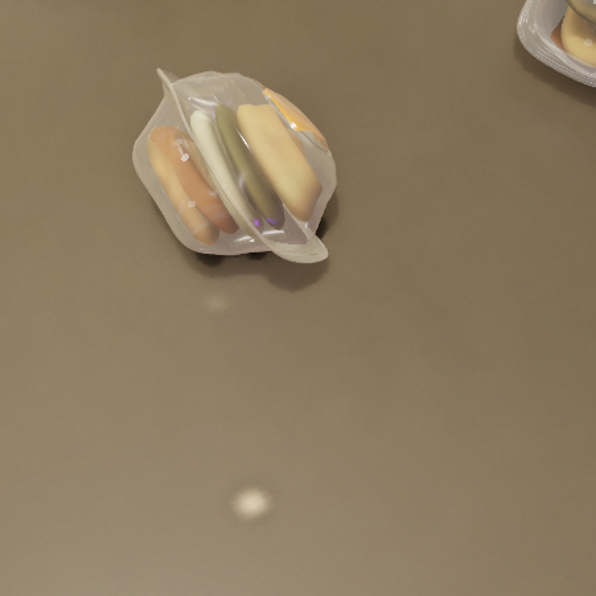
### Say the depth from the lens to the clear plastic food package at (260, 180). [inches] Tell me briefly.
About 7.0 inches from the camera.

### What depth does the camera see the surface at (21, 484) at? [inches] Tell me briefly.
7.2 inches.

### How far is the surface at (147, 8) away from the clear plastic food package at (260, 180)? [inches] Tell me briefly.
Roughly 3.1 inches in a straight line.

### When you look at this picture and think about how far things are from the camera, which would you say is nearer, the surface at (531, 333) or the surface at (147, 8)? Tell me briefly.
The surface at (531, 333), it seems.

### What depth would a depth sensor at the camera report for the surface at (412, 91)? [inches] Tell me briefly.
The camera is 9.0 inches from the surface at (412, 91).

